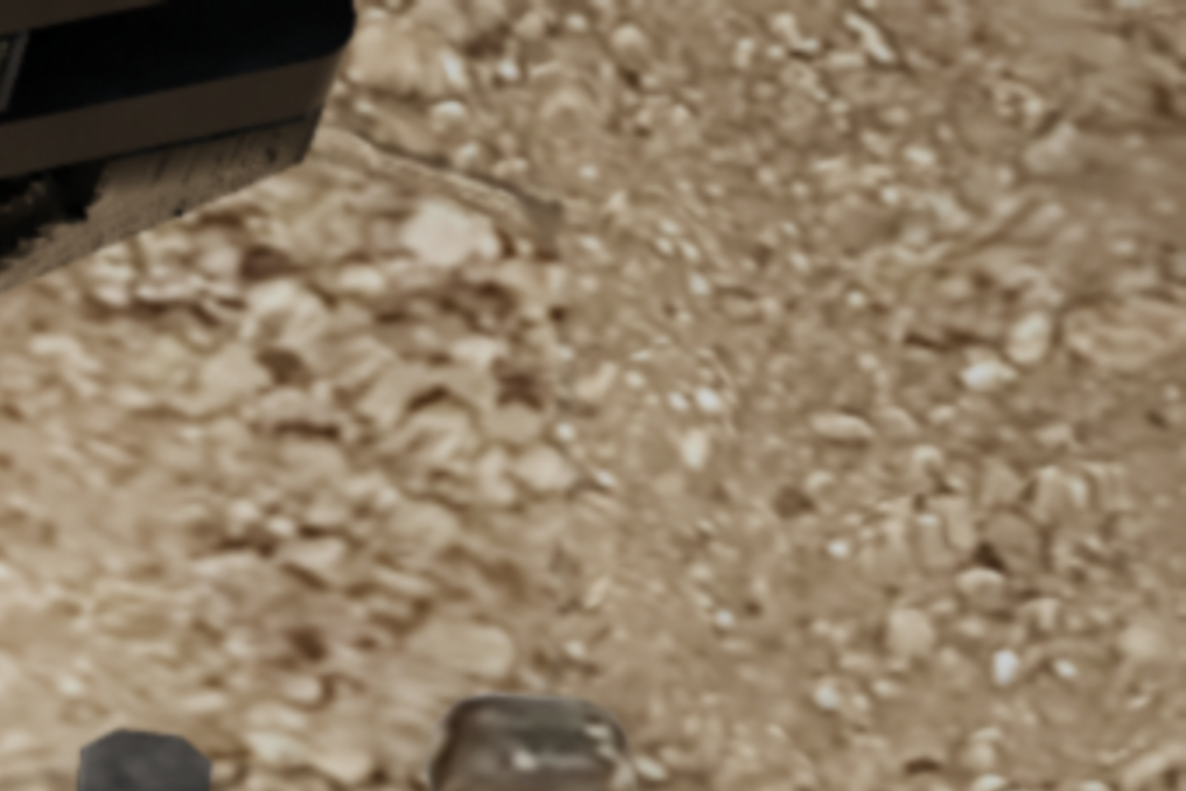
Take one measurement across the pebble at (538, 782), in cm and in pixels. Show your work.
Actual size ≈ 1.8 cm
Edge pixels: (430, 782), (632, 782)
Apparent size = 632 − 430 = 202 px
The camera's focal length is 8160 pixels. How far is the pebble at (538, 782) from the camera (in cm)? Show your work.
Depth = focal length × actual size / apparent size = 8160 × 1.8 / 202 = 72.7 cm
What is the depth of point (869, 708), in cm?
75.3
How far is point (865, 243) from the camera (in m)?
0.801
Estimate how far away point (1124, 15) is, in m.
0.822
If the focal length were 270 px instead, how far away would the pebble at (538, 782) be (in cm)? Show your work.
Depth = focal length × actual size / apparent size = 270 × 1.8 / 202 = 2.4 cm
